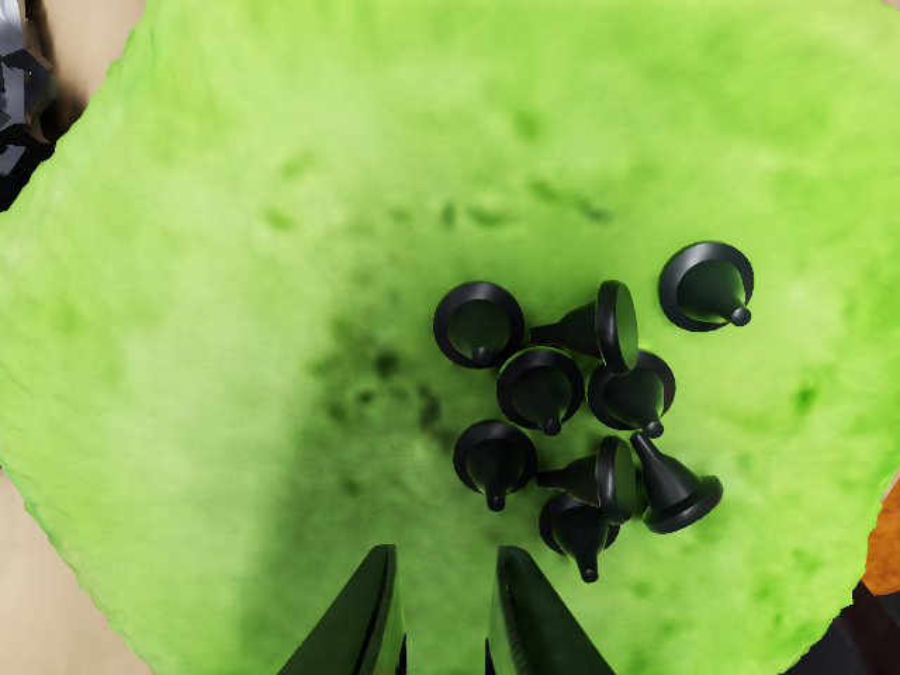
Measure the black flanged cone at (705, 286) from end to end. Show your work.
Real size ≈ 1.6 cm
Edges: (657, 286), (753, 286)
Size in the image = 753 - 657 = 96 px
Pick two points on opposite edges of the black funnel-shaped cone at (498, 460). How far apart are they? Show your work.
Real size ≈ 1.6 cm
Edges: (465, 429), (524, 485)
Size in the image = sqrt((524 - 465)^2 + (485 - 429)^2) = 81 px
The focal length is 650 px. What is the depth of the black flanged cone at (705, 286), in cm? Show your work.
Depth = focal length * real size / size in the image = 650 * 1.6 / 96 = 10.8 cm
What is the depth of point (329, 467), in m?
0.126
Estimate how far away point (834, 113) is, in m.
0.100
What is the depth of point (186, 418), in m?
0.122
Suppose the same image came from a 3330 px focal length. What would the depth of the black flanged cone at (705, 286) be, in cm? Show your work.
Depth = focal length * real size / size in the image = 3330 * 1.6 / 96 = 55.5 cm
